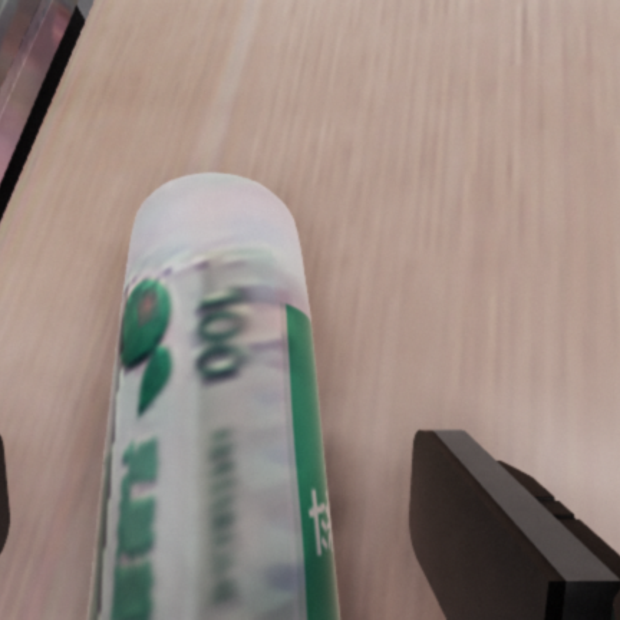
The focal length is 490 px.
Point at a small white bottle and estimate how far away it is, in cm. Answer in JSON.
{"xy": [246, 533], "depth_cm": 6.9}
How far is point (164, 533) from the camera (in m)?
0.07
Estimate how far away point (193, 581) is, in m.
0.07
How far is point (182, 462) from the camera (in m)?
0.07
